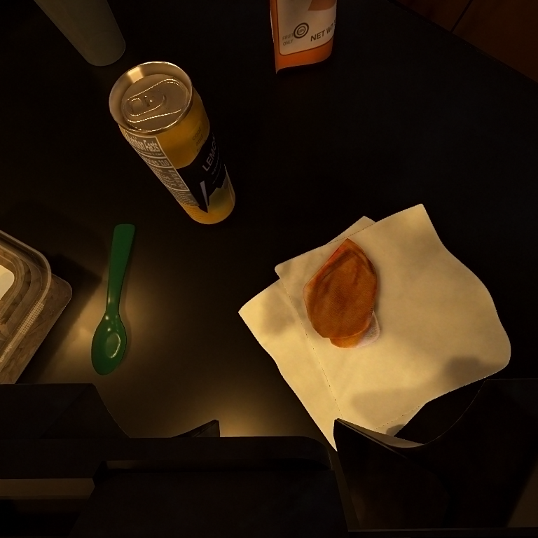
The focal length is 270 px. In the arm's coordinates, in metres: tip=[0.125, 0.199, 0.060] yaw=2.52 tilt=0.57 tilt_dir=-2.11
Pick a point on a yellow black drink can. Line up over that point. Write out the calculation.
Yellow black drink can: pixel (167, 115)
Where the gripper would land: (279, 384)
Error right in the image ≈ -0.062 m
Error up in the image ≈ 0.179 m
Image right, in the arm's axes = (cos(yaw), sin(yaw)) = (cos(2.52), sin(2.52)) = (-0.813, 0.582)
Image up, in the arm's axes = (-sin(yaw), cos(yaw)) = (-0.582, -0.813)
Move = error right × image right + error up × image up = -0.062 × (-0.813, 0.582) + 0.179 × (-0.582, -0.813) = (-0.054, -0.182) m
New position = tip + move = (0.125, 0.199) + (-0.054, -0.182) = (0.071, 0.017) m
Length of the move = √((-0.054)² + (-0.182)²) = 0.190 m
Lined up before the move (within 0.02 m)? 0.190 ≥ 0.02, so no
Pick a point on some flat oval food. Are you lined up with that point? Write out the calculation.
Flat oval food: pixel (347, 319)
Where the gripper would land: (279, 384)
Error right in the image ≈ 0.065 m
Error up in the image ≈ 0.059 m
Image right, in the arm's axes = (cos(yaw), sin(yaw)) = (cos(2.52), sin(2.52)) = (-0.813, 0.582)
Image up, in the arm's axes = (-sin(yaw), cos(yaw)) = (-0.582, -0.813)
Move = error right × image right + error up × image up = 0.065 × (-0.813, 0.582) + 0.059 × (-0.582, -0.813) = (-0.087, -0.010) m
New position = tip + move = (0.125, 0.199) + (-0.087, -0.010) = (0.038, 0.189) m
Length of the move = √((-0.087)² + (-0.010)²) = 0.088 m
Lined up (within 0.02 m)? 0.088 ≥ 0.02, so no
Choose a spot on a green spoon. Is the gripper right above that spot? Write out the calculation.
Green spoon: pixel (115, 336)
Where the gripper would land: (279, 384)
Error right in the image ≈ -0.164 m
Error up in the image ≈ 0.046 m
Image right, in the arm's axes = (cos(yaw), sin(yaw)) = (cos(2.52), sin(2.52)) = (-0.813, 0.582)
Image up, in the arm's axes = (-sin(yaw), cos(yaw)) = (-0.582, -0.813)
Move = error right × image right + error up × image up = -0.164 × (-0.813, 0.582) + 0.046 × (-0.582, -0.813) = (0.107, -0.133) m
New position = tip + move = (0.125, 0.199) + (0.107, -0.133) = (0.232, 0.066) m
Length of the move = √(0.107² + (-0.133)²) = 0.171 m
Lined up (within 0.02 m)? 0.171 ≥ 0.02, so no
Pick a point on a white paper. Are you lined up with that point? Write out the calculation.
White paper: pixel (415, 298)
Where the gripper would land: (279, 384)
Error right in the image ≈ 0.134 m
Error up in the image ≈ 0.079 m
Image right, in the arm's axes = (cos(yaw), sin(yaw)) = (cos(2.52), sin(2.52)) = (-0.813, 0.582)
Image up, in the arm's axes = (-sin(yaw), cos(yaw)) = (-0.582, -0.813)
Move = error right × image right + error up × image up = 0.134 × (-0.813, 0.582) + 0.079 × (-0.582, -0.813) = (-0.155, 0.014) m
New position = tip + move = (0.125, 0.199) + (-0.155, 0.014) = (-0.030, 0.213) m
Length of the move = √((-0.155)² + 0.014²) = 0.156 m
Lined up (within 0.02 m)? 0.156 ≥ 0.02, so no
